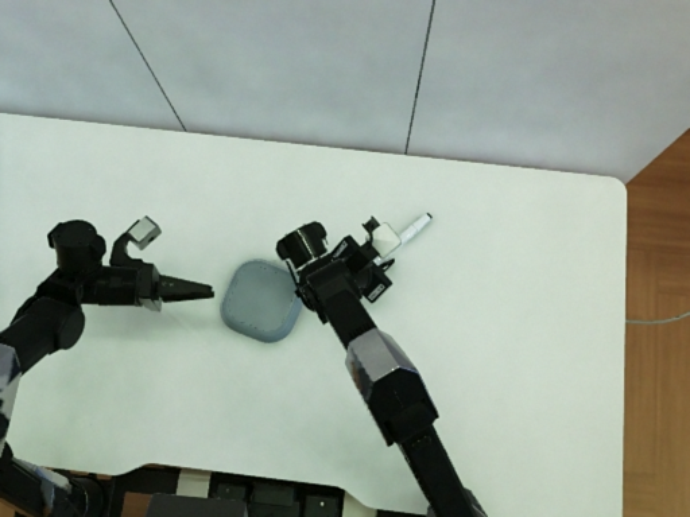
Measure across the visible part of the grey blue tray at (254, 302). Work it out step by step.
Actual span ≈ 13.0 cm
Edge pixels: (248, 336), (277, 264)
Apparent span = √((277 - 248)² + (336 - 264)²) = 78 px
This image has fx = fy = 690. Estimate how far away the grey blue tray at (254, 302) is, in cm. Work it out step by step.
Depth = focal length × actual span / apparent span = 690 × 13.0 / 78 = 115.0 cm
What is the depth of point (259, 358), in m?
1.138
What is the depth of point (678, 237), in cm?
188.5
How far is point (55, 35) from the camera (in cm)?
97.0
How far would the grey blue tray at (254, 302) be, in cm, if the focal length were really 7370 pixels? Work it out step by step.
Depth = focal length × actual span / apparent span = 7370 × 13.0 / 78 = 1228.3 cm
